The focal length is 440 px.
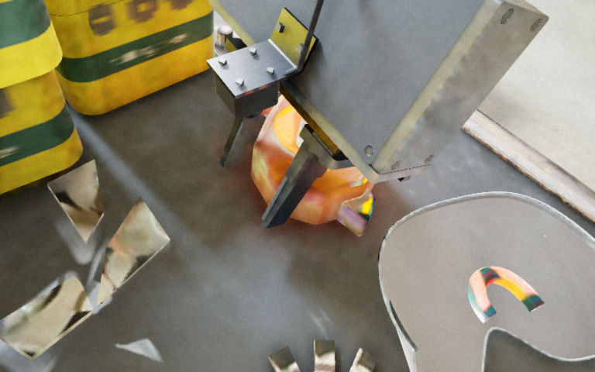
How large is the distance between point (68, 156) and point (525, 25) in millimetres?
253

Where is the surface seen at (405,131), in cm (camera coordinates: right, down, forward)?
(4.2, -2.1, 17.1)

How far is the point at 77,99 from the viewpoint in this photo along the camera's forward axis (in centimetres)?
31.8

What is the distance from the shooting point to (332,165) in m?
0.21

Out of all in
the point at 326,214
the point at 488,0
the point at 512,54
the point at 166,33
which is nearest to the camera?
the point at 488,0

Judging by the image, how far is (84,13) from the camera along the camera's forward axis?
0.891 ft

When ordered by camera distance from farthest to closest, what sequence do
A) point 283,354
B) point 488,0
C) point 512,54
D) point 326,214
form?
point 326,214
point 283,354
point 512,54
point 488,0

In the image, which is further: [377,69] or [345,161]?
[345,161]

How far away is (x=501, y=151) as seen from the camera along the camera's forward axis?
361 millimetres

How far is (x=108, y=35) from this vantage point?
0.29 m

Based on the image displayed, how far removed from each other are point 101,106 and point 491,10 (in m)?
0.28

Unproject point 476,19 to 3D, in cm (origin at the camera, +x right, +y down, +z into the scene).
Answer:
(5.9, -5.5, 14.6)

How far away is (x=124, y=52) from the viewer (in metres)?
0.31

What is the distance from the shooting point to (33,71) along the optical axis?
21.7 centimetres

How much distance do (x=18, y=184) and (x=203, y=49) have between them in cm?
17.3

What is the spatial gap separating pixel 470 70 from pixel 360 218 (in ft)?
0.43

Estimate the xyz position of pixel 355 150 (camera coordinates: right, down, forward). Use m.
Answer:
(0.025, -0.015, 0.190)

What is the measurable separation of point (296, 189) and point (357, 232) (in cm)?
6.2

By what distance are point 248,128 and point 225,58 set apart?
0.245ft

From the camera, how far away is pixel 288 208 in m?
0.26

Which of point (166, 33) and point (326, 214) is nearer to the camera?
point (326, 214)

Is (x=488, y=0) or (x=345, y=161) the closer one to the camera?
(x=488, y=0)

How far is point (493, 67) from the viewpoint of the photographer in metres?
0.17
